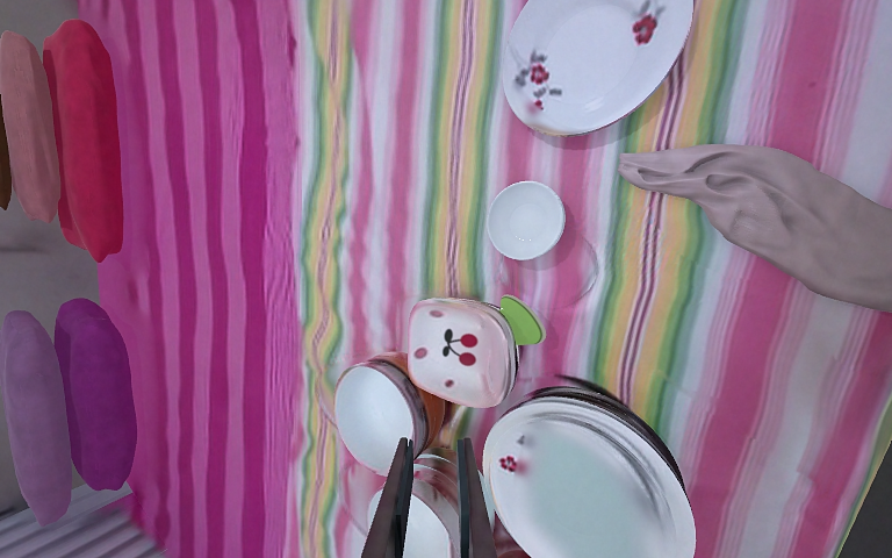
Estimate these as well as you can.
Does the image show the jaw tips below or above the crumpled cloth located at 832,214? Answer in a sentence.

In the image, the jaw tips are below the crumpled cloth located at 832,214.

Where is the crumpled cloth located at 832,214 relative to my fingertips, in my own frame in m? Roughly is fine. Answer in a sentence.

Measured from the fingertips in the gripper frame, the crumpled cloth located at 832,214 lies 0.27 meters to the right, 0.13 meters up and 0.07 meters forward.

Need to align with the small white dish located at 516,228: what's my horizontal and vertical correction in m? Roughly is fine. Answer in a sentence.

The end effector points straight at the small white dish located at 516,228 after shifting 0.08 meters to the right and 0.12 meters up.

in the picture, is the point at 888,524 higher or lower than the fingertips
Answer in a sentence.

In the picture, the point at 888,524 appears lower than the fingertips.

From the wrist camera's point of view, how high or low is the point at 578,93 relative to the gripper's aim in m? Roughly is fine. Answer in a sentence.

On the wrist cam picture, the point at 578,93 is away from where the fingers aim, vertically, by 0.25 meters up.

